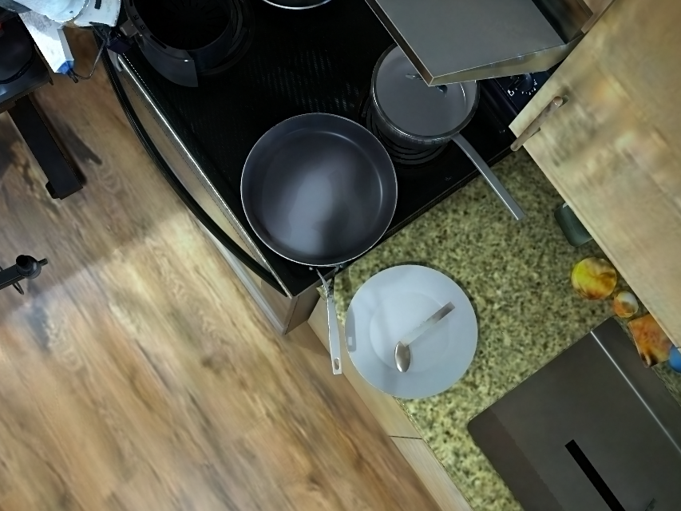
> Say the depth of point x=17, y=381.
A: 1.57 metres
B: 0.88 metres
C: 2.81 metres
C
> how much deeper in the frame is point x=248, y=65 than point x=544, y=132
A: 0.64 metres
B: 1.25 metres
A
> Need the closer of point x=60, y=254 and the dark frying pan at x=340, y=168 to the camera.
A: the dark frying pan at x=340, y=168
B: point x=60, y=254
A
